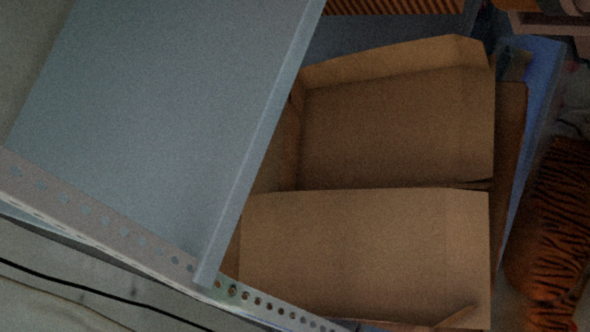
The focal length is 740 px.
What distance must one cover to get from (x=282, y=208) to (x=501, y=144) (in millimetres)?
326

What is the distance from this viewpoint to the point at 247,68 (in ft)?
2.71

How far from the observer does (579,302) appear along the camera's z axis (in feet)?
5.03

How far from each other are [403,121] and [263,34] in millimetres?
336

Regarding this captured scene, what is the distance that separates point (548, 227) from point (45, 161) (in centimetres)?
102.0

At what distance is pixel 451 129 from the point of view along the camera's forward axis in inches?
41.47

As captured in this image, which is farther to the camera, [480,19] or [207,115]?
[480,19]

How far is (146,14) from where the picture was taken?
0.95m

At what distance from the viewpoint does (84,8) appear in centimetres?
102.6

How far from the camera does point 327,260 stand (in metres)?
1.05

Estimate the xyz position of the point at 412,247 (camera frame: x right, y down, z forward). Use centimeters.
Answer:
(15.8, 10.9, 99.1)

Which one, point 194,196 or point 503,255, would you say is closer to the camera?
point 194,196

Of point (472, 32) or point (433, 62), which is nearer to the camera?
point (433, 62)

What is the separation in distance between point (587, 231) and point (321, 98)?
67.6 centimetres

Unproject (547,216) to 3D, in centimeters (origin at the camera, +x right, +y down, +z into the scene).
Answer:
(51.8, 10.3, 151.7)

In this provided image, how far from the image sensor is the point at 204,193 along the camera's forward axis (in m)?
0.79

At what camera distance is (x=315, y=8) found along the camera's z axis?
2.731 feet
